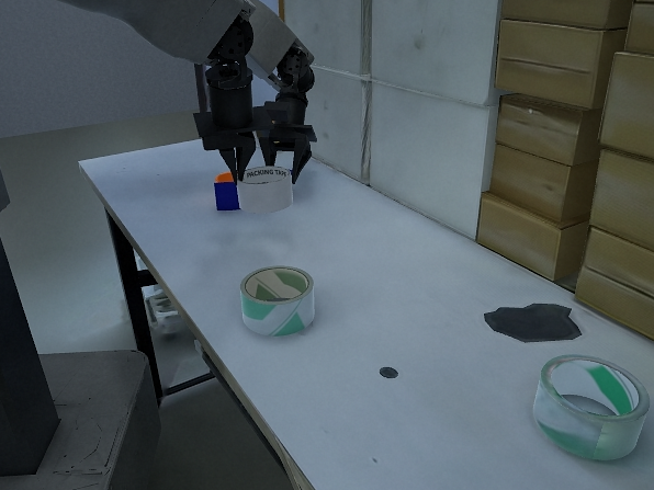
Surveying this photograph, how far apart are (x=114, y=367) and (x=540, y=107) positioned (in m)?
0.912

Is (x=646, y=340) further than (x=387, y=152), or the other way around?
(x=387, y=152)

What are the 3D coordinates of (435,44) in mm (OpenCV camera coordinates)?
(164, -305, 838)

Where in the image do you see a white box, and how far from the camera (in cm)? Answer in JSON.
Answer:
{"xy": [446, 135], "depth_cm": 87.3}

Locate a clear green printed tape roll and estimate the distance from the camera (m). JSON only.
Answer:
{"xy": [618, 388], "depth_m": 0.538}

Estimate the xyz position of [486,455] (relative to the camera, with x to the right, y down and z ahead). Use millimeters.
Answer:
(146, 193, 504)

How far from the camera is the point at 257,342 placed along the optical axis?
65.1cm

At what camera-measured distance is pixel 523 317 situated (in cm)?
69.3

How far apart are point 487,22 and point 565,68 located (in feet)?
0.449

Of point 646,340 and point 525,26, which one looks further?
point 525,26

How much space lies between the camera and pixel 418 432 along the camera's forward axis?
0.528m

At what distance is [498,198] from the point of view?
818 mm

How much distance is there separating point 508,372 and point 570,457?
118mm

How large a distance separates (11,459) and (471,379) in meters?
0.734

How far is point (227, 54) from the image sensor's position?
66.5cm

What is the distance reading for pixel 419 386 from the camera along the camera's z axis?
58.4cm

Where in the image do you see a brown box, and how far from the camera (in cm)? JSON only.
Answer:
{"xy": [519, 234], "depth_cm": 79.5}

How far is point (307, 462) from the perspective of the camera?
49.7 centimetres

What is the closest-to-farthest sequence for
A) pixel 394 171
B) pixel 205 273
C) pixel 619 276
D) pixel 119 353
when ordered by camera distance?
pixel 619 276
pixel 205 273
pixel 394 171
pixel 119 353

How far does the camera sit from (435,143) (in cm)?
89.9
